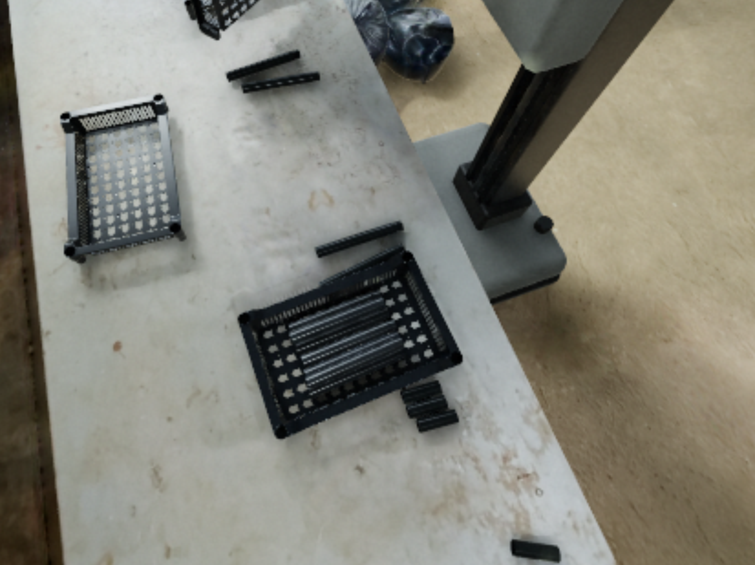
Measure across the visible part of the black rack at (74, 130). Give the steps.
Actual size ≈ 16.7 cm
Edge pixels: (65, 186), (175, 171)
Apparent size = √((175 - 65)² + (186 - 171)²) = 111 px
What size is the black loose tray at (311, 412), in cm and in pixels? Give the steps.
Actual size ≈ 25.8 cm
Edge pixels: (255, 379), (436, 302)
Apparent size = √((436 - 255)² + (379 - 302)²) = 197 px
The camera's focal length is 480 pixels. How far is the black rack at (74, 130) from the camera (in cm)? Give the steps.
Distance = focal length × actual size / apparent size = 480 × 16.7 / 111 = 72.2 cm
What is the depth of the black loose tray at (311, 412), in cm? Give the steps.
Distance = focal length × actual size / apparent size = 480 × 25.8 / 197 = 62.9 cm
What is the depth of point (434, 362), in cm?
63.4
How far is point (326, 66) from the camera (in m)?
0.875
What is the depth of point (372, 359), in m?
0.637
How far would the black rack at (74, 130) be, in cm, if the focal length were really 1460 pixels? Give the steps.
Distance = focal length × actual size / apparent size = 1460 × 16.7 / 111 = 219.7 cm
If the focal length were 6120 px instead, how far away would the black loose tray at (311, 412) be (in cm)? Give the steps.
Distance = focal length × actual size / apparent size = 6120 × 25.8 / 197 = 801.5 cm
